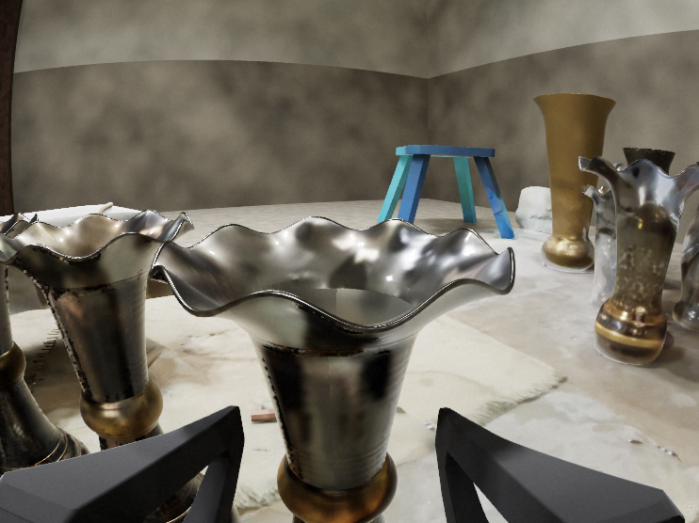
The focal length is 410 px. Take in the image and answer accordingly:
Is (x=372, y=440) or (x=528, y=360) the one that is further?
(x=528, y=360)

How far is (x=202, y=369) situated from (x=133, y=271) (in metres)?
0.537

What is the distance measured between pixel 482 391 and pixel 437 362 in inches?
4.45

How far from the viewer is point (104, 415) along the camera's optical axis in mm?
149

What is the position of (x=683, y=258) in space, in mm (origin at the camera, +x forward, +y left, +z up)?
(725, -782, 0)

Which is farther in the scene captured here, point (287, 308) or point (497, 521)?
point (497, 521)

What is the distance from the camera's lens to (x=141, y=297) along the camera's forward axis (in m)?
0.158

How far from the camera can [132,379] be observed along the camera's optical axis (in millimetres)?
157

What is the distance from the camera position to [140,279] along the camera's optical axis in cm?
15.3

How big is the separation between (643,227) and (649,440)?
1.152ft

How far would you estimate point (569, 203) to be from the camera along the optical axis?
1184mm

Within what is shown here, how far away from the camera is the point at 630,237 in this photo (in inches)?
22.91

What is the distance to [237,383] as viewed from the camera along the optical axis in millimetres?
590

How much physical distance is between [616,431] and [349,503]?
1.635 ft

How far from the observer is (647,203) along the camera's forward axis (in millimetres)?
538

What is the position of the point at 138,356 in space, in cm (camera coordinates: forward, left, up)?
(16.0, 9.3, -4.3)

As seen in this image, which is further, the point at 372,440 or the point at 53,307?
the point at 53,307

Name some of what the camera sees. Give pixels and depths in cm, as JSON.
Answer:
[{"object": "blue stool", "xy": [414, 158], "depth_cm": 179.9}, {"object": "ruffled metallic vase", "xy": [633, 310], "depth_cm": 59.2}]
